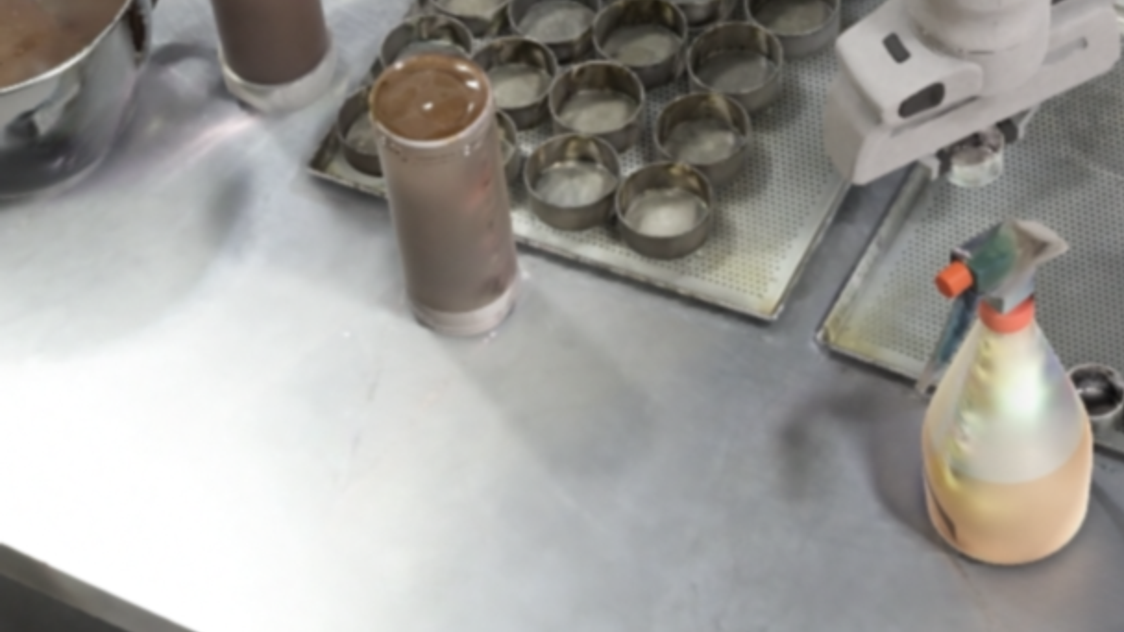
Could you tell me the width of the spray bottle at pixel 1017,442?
Best guess: 0.10 m.

